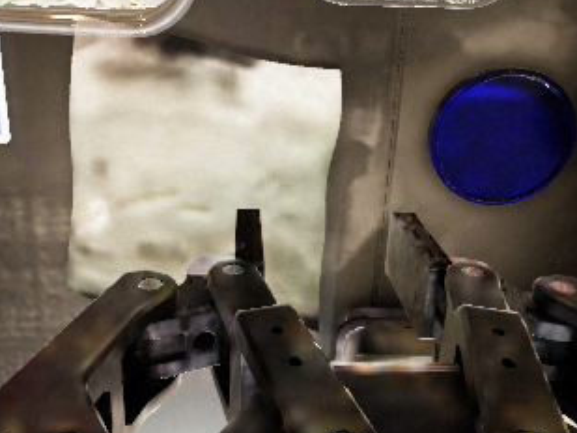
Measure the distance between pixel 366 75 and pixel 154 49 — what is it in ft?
0.426

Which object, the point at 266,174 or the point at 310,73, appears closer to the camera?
the point at 310,73

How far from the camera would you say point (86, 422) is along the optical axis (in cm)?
8.1

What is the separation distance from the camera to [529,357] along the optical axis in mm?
95

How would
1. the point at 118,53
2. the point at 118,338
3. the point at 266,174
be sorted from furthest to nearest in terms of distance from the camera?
the point at 266,174
the point at 118,53
the point at 118,338

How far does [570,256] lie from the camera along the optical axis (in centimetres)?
38.3

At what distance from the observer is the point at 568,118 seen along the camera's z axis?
33.2 centimetres

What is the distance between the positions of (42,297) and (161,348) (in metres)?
0.296

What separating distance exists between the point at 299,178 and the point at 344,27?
3.84 inches

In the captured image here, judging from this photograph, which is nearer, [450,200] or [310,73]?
[310,73]

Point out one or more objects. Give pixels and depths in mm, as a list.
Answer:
- blue round lid [499, 118]: 331 mm

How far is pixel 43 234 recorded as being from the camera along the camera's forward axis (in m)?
0.357

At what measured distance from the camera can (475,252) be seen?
14.90 inches

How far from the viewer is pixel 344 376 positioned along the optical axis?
99 millimetres

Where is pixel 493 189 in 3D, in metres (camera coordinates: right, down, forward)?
(0.131, -0.018, 0.350)

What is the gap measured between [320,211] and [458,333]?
0.249 meters

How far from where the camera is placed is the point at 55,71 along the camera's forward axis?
315mm

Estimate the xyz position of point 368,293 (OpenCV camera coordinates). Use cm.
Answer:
(5.6, 5.3, 38.7)
